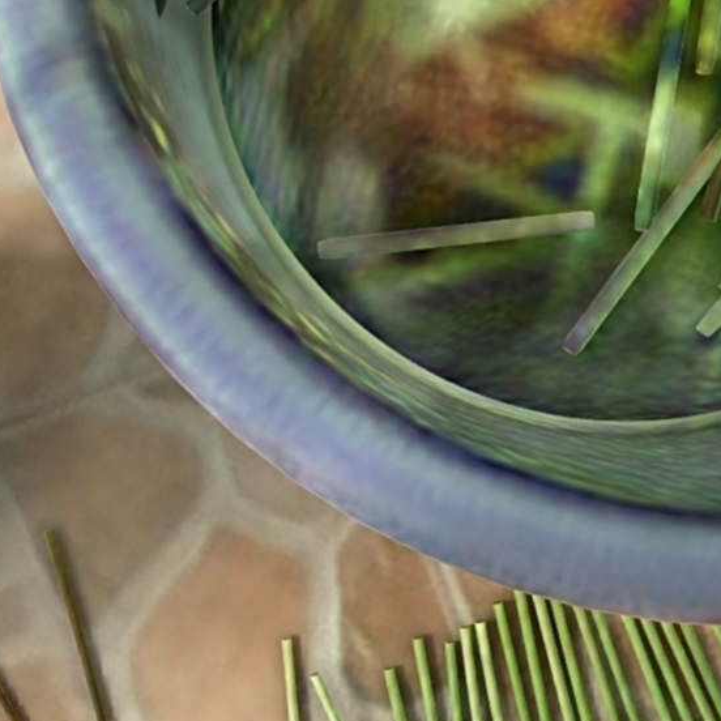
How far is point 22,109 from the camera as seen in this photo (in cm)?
15.2

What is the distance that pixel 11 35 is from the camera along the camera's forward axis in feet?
0.499

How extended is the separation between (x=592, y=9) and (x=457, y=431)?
0.100 meters

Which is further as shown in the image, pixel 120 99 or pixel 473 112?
pixel 473 112

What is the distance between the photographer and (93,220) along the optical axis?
151mm

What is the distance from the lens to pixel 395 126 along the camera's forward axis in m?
0.213

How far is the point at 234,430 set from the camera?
153mm

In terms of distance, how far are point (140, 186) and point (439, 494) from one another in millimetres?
67

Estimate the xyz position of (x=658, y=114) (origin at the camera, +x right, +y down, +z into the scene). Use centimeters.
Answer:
(6.0, -5.0, 19.4)

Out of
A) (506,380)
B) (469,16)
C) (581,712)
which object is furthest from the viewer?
(581,712)

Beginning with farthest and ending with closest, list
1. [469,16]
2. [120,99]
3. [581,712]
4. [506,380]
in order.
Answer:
[581,712]
[506,380]
[469,16]
[120,99]

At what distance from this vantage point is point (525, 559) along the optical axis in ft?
0.493

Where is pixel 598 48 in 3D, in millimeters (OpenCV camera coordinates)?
(50, -66, 202)

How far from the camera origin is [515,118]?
20.5 centimetres

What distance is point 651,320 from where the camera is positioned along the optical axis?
0.710 ft

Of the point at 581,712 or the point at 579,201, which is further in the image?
the point at 581,712

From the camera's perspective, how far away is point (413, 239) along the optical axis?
19.3 cm

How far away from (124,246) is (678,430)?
143 mm

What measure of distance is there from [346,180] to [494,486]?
0.094 meters

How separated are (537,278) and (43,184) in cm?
10.9

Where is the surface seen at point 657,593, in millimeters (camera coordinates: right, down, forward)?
(46, 36, 150)

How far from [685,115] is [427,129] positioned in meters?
0.054

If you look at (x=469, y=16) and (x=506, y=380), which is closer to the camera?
(x=469, y=16)
